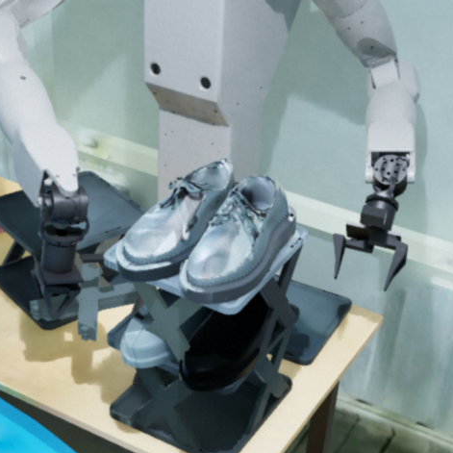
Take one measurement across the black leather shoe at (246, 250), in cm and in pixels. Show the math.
Actual span ≈ 11.7 cm
Edges: (209, 225), (271, 267)
Span in the image = √((271 − 209)² + (267 − 225)²) = 75 px
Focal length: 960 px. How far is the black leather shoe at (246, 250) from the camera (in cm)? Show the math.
Distance from the camera = focal length × actual span / span in the image = 960 × 11.7 / 75 = 149.8 cm
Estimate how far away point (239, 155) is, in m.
2.109
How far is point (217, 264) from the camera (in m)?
1.427
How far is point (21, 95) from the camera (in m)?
1.682
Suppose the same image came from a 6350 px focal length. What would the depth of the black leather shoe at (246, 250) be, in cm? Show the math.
Distance from the camera = focal length × actual span / span in the image = 6350 × 11.7 / 75 = 990.6 cm
